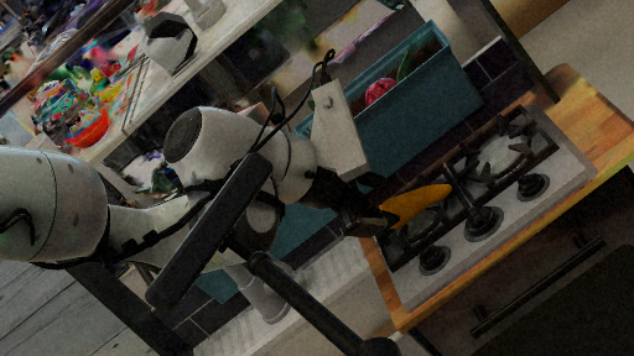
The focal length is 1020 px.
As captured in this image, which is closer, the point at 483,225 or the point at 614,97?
the point at 483,225

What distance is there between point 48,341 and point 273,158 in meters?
0.56

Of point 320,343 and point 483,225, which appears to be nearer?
point 483,225

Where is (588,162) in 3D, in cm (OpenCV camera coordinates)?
(34.6, -2.0, 129.8)

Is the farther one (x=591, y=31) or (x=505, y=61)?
(x=591, y=31)

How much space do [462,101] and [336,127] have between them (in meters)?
0.31

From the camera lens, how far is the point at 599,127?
4.395 feet

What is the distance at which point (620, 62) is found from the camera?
2.45 m

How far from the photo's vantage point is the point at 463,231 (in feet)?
4.41

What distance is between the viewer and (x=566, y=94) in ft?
4.73

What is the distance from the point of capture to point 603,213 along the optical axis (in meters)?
1.31

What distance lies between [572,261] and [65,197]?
656 millimetres

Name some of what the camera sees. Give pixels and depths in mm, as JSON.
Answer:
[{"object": "stove knob", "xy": [528, 187], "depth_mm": 1302}, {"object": "toy carrot", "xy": [409, 203], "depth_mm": 1390}]

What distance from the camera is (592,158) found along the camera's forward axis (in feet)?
4.28

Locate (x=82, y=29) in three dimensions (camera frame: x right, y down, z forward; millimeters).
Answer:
(-306, -195, 1330)

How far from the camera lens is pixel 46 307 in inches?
59.35

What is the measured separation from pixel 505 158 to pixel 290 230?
0.34m

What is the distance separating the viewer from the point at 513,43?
1395mm
